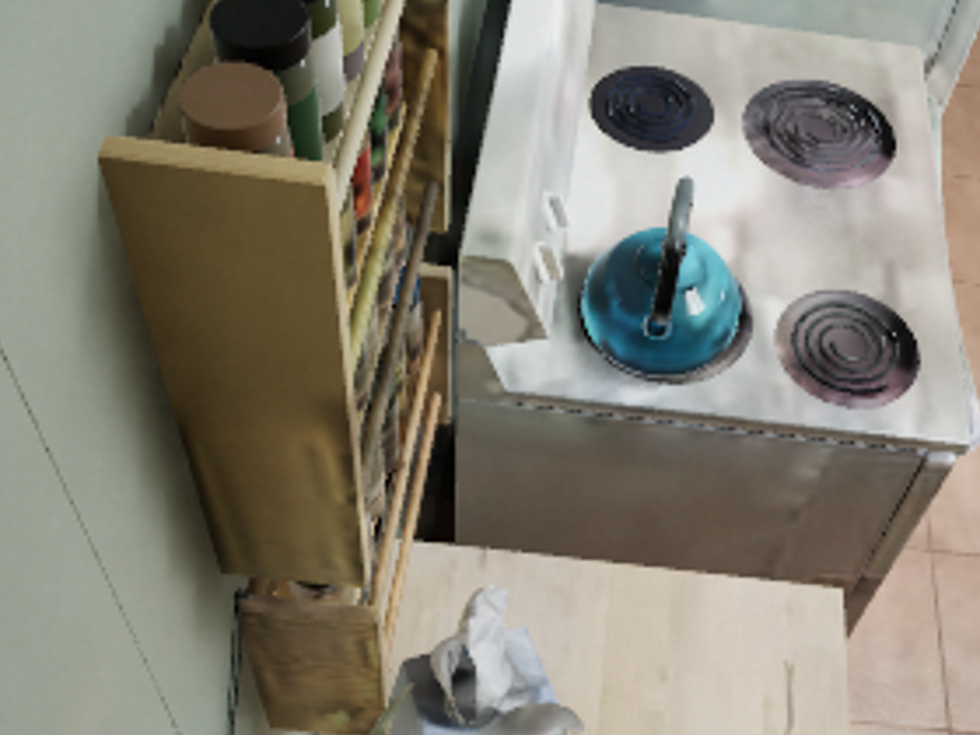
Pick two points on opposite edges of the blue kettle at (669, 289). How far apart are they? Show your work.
Actual size ≈ 18.8 cm
Edges: (620, 238), (727, 349)
Apparent size = sqrt((727 - 620)^2 + (349 - 238)^2) = 154 px
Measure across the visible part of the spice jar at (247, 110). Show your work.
Actual size ≈ 4.3 cm
Edges: (179, 110), (286, 110)
Apparent size = 286 - 179 = 107 px
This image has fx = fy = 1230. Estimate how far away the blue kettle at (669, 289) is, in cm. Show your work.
Depth = focal length * actual size / apparent size = 1230 * 18.8 / 154 = 150.2 cm
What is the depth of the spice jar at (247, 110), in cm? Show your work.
Depth = focal length * actual size / apparent size = 1230 * 4.3 / 107 = 49.4 cm
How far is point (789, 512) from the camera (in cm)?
164.6
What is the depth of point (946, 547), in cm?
247.8
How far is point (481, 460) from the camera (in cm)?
158.7
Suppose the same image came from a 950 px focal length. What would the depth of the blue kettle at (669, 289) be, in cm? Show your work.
Depth = focal length * actual size / apparent size = 950 * 18.8 / 154 = 116.0 cm
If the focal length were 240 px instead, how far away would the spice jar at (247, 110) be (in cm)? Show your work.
Depth = focal length * actual size / apparent size = 240 * 4.3 / 107 = 9.6 cm
